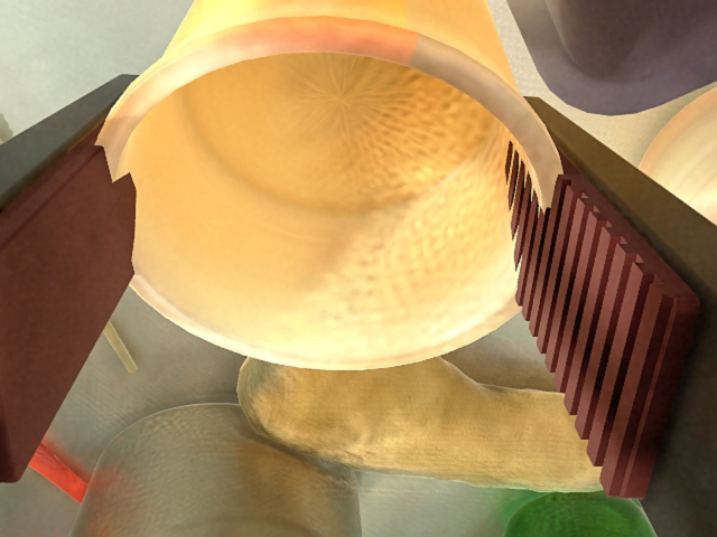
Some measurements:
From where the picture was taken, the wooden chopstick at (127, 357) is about 15.3 inches away.
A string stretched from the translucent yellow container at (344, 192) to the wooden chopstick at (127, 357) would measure 11.4 inches.
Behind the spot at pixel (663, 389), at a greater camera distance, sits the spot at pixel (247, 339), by 2.1 inches.
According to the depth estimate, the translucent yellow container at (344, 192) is 5.2 inches from the camera.
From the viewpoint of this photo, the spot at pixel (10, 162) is 3.0 inches away.
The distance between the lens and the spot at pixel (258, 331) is 4.6 inches.
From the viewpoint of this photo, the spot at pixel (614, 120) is 11.5 inches away.
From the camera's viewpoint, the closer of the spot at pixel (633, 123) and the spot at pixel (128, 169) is the spot at pixel (128, 169).
